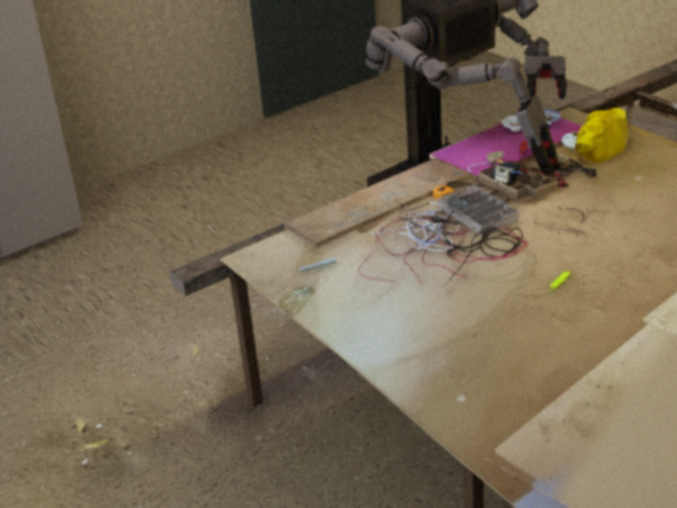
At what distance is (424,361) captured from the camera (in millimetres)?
3391

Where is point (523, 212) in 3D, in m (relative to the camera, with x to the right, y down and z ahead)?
(0.698, -0.155, 4.120)

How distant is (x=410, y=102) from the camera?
497.6 cm

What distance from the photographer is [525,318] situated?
11.635ft

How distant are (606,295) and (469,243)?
22.18 inches

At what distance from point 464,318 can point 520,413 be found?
0.50 metres

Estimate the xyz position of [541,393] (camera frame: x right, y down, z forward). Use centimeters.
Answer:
(59.8, 40.9, 322.2)

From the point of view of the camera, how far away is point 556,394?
10.537ft

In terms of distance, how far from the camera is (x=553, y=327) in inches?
137.57

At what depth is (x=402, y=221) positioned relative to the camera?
4130 mm

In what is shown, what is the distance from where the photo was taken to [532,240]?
155.36 inches

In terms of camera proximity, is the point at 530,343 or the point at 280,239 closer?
the point at 530,343

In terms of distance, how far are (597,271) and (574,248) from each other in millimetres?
163

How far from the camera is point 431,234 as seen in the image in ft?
13.09

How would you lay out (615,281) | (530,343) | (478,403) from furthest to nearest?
(615,281), (530,343), (478,403)

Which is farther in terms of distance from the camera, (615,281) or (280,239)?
(280,239)

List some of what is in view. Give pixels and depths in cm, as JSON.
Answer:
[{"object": "dark blue contactor", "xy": [512, 169], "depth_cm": 421.1}, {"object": "yellow plastic bag", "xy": [603, 128], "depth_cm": 437.7}, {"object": "wooden plank", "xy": [342, 217], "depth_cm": 414.6}]

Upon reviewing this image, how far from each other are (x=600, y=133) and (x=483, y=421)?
167.7 centimetres
